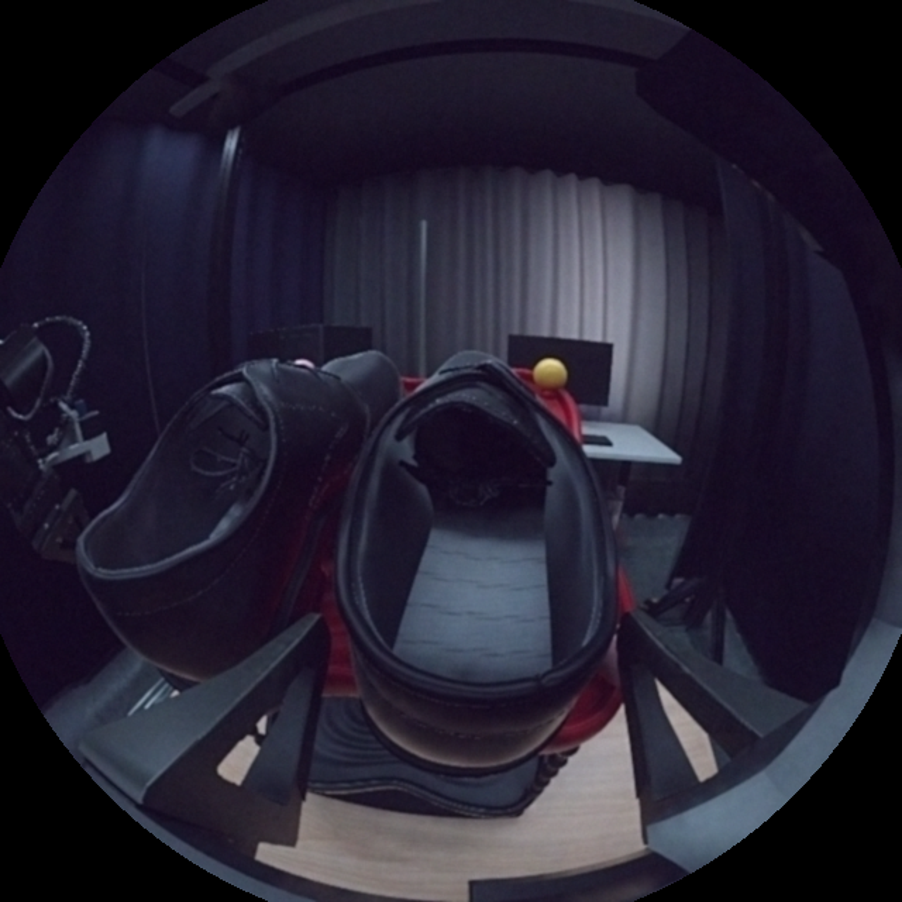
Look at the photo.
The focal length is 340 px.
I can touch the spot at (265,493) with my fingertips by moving 0.07 meters to the left, 0.03 meters up and 0.02 meters forward.
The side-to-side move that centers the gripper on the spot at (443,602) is 0.01 meters to the left.
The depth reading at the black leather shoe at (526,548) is 0.15 meters.
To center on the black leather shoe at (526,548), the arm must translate right.
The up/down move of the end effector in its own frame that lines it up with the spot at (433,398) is 0.06 meters up.
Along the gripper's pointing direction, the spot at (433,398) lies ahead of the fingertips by 0.05 meters.
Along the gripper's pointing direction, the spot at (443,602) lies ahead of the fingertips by 0.03 meters.
